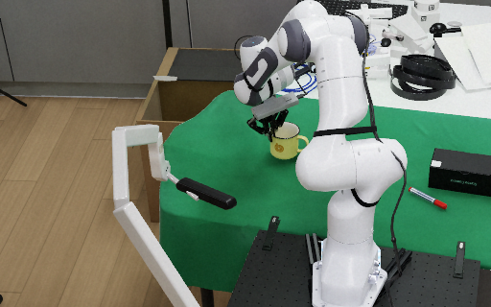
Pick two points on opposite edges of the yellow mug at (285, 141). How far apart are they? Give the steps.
True size ≈ 11.4 cm
Edges: (271, 154), (300, 130)
Size in pixels = √((300 - 271)² + (154 - 130)²) = 38 px
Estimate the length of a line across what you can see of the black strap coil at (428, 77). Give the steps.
True size ≈ 22.1 cm
Edges: (391, 77), (455, 77)
Size in pixels = 455 - 391 = 64 px
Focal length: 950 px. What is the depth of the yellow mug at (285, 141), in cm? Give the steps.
Distance = focal length · true size / size in pixels = 950 · 11.4 / 38 = 285.0 cm
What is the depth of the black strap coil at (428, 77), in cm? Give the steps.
Distance = focal length · true size / size in pixels = 950 · 22.1 / 64 = 328.0 cm
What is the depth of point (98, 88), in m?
4.70
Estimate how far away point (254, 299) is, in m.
2.38
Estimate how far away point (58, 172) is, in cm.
421.5
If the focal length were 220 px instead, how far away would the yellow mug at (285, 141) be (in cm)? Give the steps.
Distance = focal length · true size / size in pixels = 220 · 11.4 / 38 = 66.0 cm
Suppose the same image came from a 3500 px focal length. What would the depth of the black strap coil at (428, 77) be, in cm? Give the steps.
Distance = focal length · true size / size in pixels = 3500 · 22.1 / 64 = 1208.6 cm
